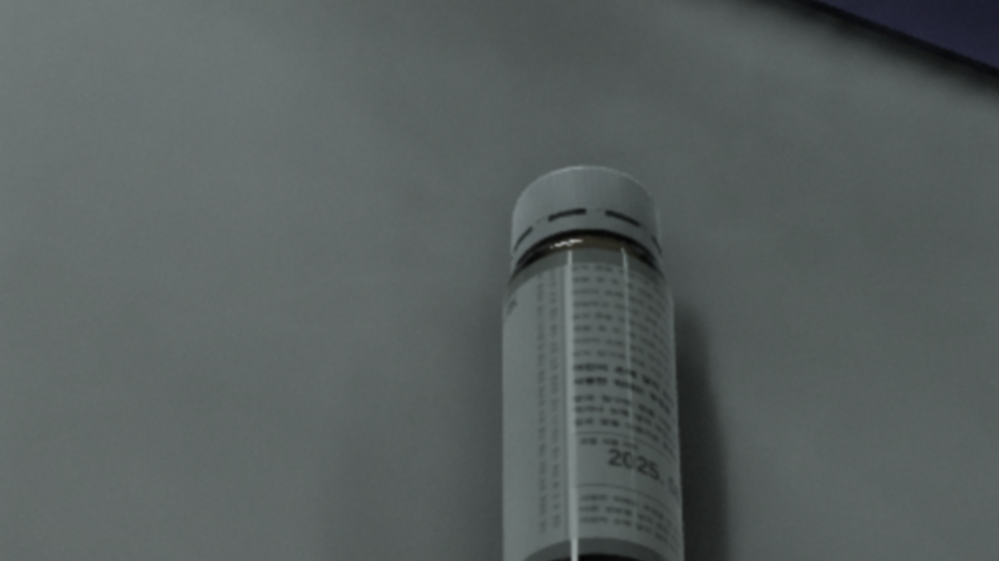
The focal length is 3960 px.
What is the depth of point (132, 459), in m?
0.553
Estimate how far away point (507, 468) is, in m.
0.530
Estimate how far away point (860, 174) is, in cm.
59.2
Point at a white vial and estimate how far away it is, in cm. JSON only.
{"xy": [589, 413], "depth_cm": 52.6}
